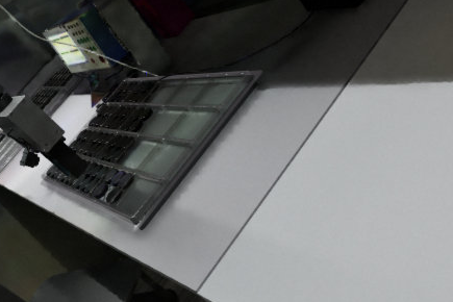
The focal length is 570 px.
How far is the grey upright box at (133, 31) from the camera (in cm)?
119.3
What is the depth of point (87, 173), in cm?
106.9
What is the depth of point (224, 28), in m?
1.184
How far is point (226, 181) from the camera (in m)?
0.769
